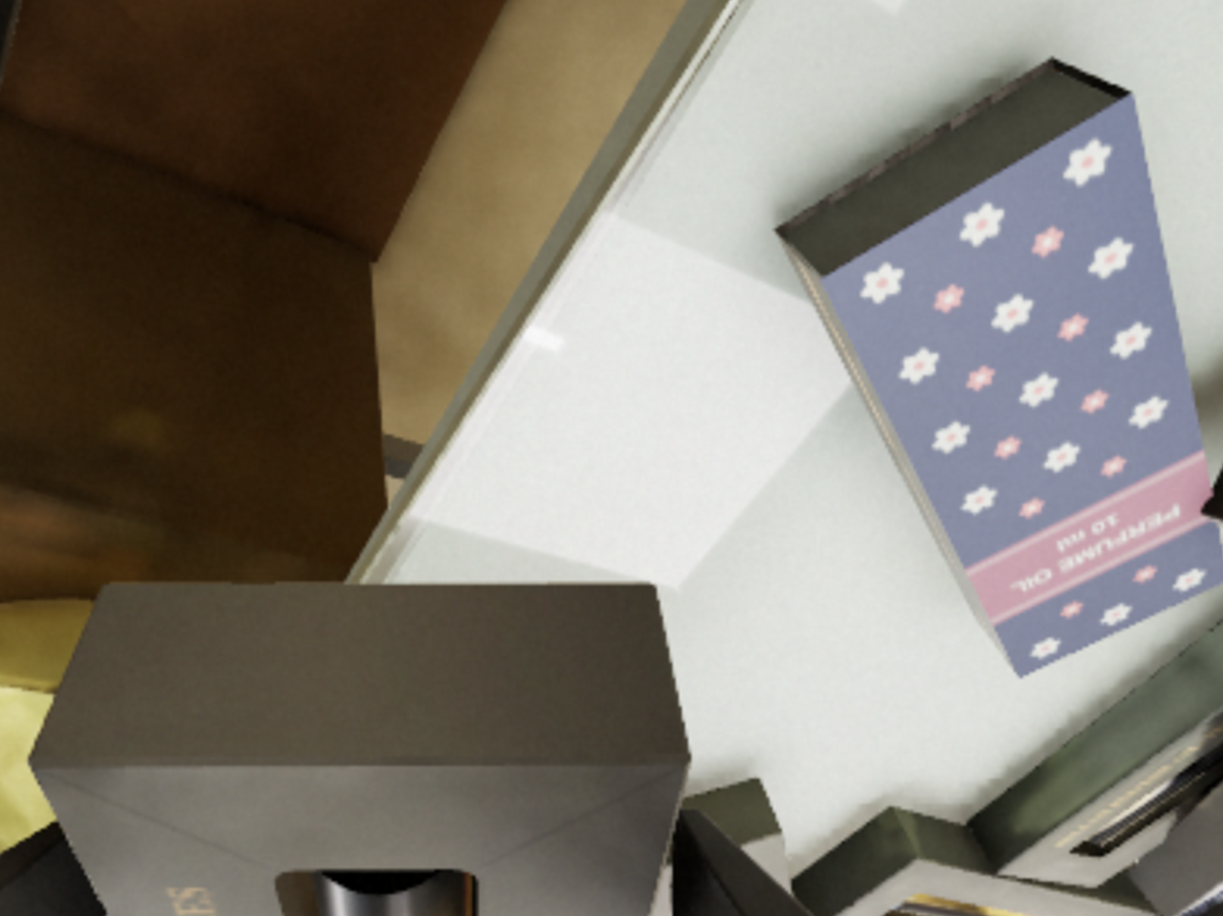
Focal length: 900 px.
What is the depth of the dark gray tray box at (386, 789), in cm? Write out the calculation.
True size ~ 5.7 cm
Opposite edges: (43, 792), (684, 788)
Apparent size = sqrt((684 - 43)**2 + (792 - 788)**2) = 641 px
Depth = focal length * true size / apparent size = 900 * 5.7 / 641 = 8.0 cm
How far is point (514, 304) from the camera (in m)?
0.218
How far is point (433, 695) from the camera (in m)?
0.083
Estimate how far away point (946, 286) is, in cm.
17.3
